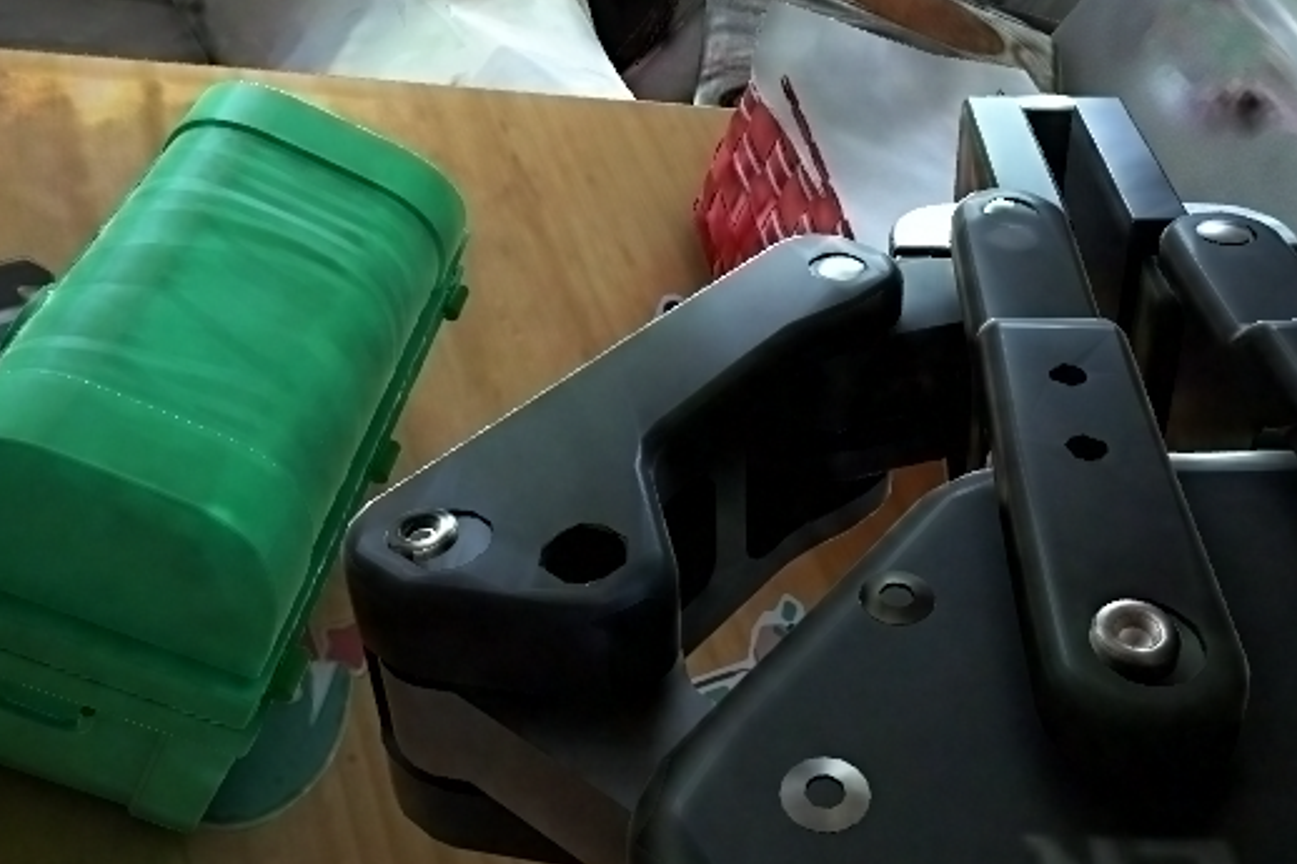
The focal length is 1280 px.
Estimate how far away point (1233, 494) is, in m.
0.10
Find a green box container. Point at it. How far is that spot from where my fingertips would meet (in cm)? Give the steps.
Where the fingertips would meet: at (1033, 168), depth: about 17.0 cm
Green box container: at (204, 492), depth: about 21.9 cm
Ahead = object depth - fingertip depth = 21.9 - 17.0 = 4.9 cm
Right of the fingertips: about -13.1 cm
Down from the fingertips: about 5.0 cm
Straight-line distance = sqrt(ahead^2 + right^2 + down^2) = sqrt(4.9^2 + (-13.1)^2 + 5.0^2) = 14.9 cm
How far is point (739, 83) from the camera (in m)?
1.34
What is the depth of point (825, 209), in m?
0.40
